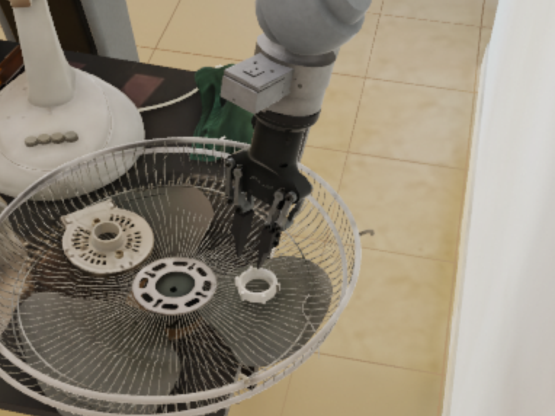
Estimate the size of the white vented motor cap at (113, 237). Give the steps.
Real span ≈ 10.6 cm
Opposite edges: (64, 256), (149, 224)
Span in pixels = √((149 − 64)² + (256 − 224)²) = 91 px
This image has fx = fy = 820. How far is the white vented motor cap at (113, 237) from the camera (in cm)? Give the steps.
Distance from the camera = focal length × real span / span in pixels = 820 × 10.6 / 91 = 95.5 cm
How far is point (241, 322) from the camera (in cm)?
90.0
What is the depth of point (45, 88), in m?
1.073
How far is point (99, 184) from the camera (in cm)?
106.4
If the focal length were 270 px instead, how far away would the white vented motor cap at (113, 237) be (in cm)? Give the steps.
Distance from the camera = focal length × real span / span in pixels = 270 × 10.6 / 91 = 31.5 cm
